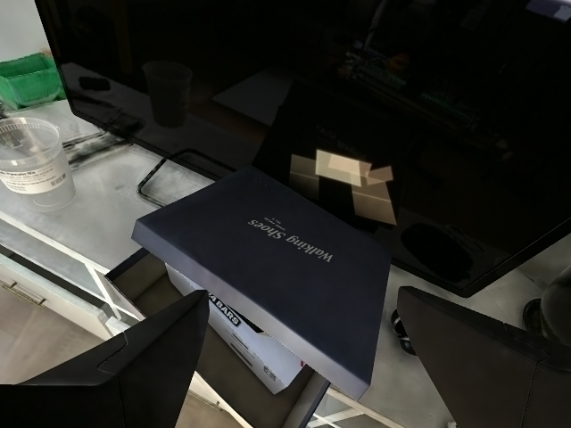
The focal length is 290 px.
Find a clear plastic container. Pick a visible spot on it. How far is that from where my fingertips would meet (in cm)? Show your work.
Where the fingertips would meet: at (304, 301), depth ≈ 10.7 cm
Clear plastic container: at (28, 144), depth ≈ 51.7 cm
Ahead = object depth − fingertip depth = 51.7 − 10.7 = 41.0 cm
Right of the fingertips ≈ -47.1 cm
Down from the fingertips ≈ -15.8 cm
Straight-line distance = √(ahead² + right² + down²) = √(41.0² + (-47.1)² + (-15.8)²) = 64.4 cm
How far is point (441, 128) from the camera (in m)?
0.391
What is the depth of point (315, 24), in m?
0.367
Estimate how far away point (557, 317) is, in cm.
51.8
